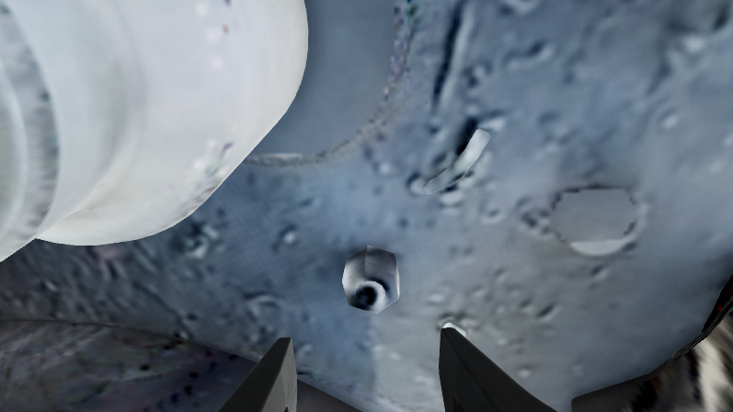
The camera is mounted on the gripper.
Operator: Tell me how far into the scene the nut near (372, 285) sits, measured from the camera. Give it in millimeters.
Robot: 139 mm
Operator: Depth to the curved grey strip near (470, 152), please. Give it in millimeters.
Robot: 120 mm
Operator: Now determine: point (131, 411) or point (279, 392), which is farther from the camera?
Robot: point (131, 411)
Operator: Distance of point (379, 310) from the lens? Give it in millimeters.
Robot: 132 mm
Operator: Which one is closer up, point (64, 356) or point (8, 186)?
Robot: point (8, 186)
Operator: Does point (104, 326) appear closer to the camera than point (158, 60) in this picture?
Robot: no
